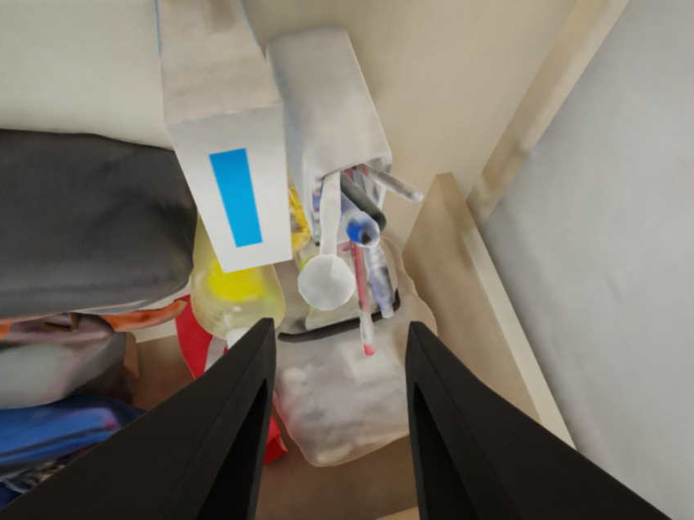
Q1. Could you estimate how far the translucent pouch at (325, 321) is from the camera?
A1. 17.3 in

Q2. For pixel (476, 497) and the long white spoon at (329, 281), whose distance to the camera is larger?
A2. the long white spoon at (329, 281)

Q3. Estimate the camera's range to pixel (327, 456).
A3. 18.1 in

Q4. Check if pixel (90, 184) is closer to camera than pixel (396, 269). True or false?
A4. true

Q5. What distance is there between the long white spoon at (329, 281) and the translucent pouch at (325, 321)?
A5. 12.3 in

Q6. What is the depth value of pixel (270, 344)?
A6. 4.4 in

